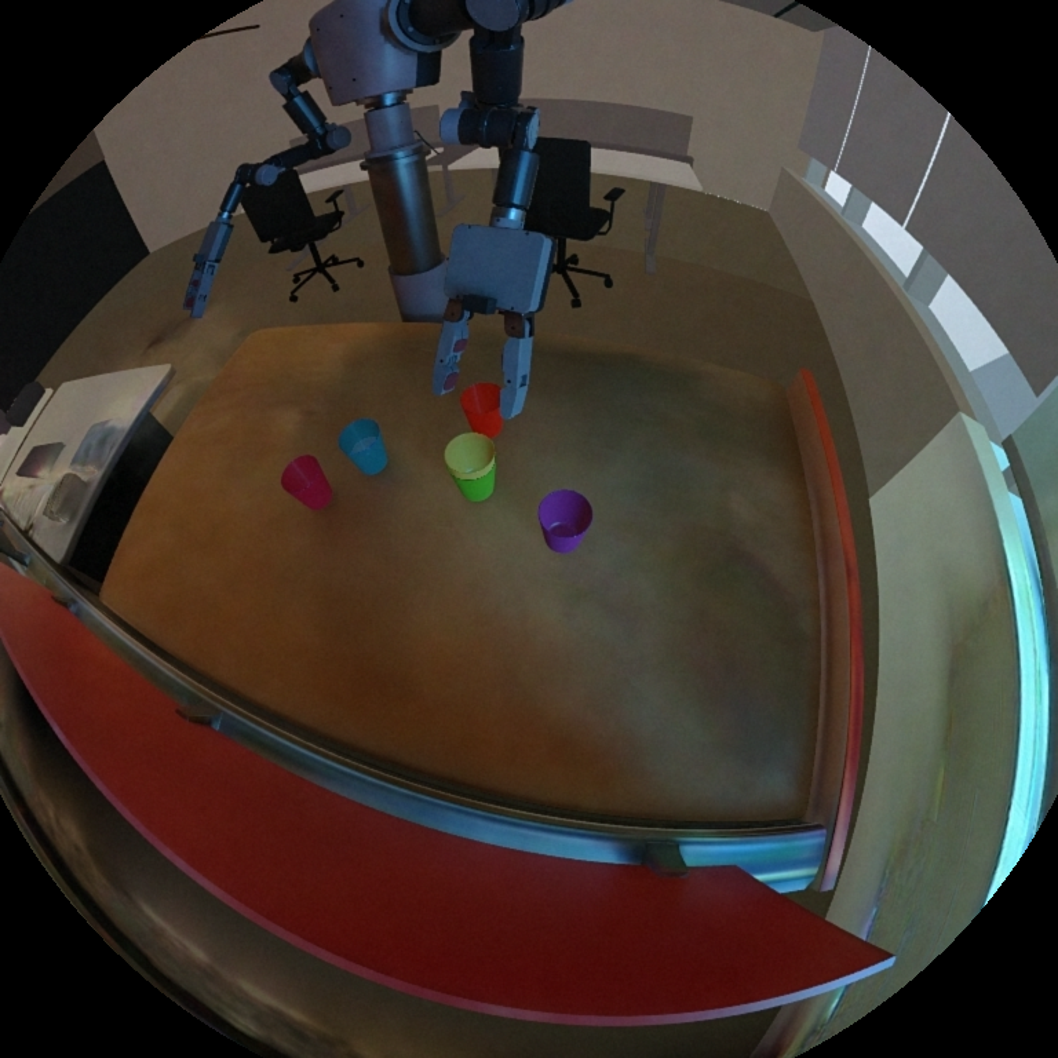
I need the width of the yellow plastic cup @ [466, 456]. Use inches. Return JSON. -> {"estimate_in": 3.2}
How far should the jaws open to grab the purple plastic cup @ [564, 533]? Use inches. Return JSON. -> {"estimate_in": 3.2}
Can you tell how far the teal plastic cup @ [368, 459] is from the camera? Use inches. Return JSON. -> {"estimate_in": 26.0}
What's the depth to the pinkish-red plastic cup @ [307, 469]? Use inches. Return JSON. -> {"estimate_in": 26.1}
